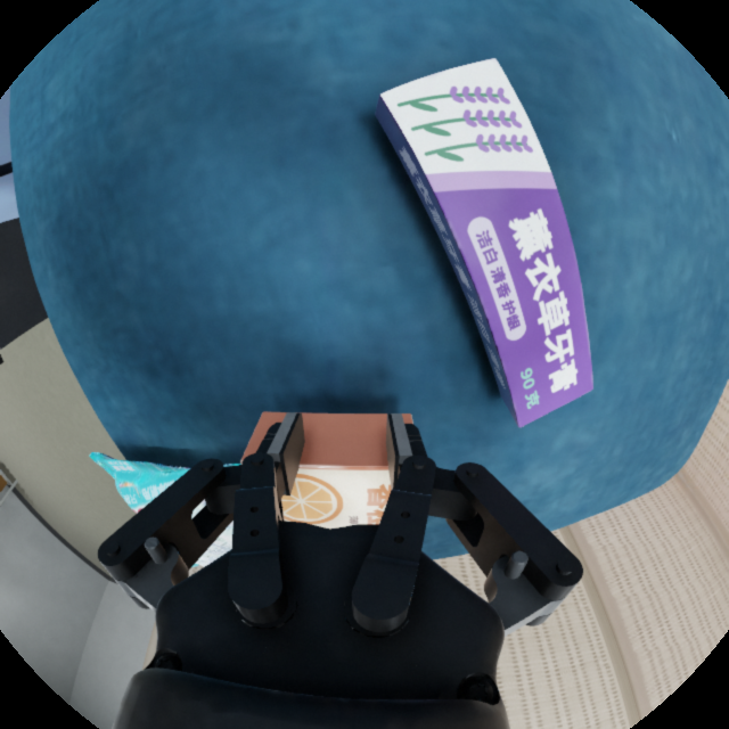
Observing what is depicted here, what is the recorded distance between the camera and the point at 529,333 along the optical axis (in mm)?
136

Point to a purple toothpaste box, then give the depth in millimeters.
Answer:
[537, 322], 133 millimeters

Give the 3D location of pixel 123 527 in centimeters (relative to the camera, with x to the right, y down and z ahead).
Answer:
(-7.3, 4.9, 6.5)

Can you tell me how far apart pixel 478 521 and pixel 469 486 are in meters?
0.021

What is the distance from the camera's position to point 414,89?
0.277 feet

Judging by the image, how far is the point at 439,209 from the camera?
113 mm

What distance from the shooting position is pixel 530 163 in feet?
0.317

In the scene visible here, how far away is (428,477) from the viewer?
0.321 ft

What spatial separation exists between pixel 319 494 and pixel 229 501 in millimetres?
57

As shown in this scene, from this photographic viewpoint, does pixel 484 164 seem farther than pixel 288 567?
Yes

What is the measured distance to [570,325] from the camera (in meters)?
0.134

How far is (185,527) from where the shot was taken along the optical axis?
3.11 inches

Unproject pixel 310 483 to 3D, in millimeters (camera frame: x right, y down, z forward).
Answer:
(-27, 59, 144)

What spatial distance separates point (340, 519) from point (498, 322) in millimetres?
132

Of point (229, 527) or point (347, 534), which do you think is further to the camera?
point (229, 527)

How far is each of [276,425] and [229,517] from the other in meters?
0.050

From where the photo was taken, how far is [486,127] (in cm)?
9.0

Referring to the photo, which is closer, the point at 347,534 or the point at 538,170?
the point at 347,534
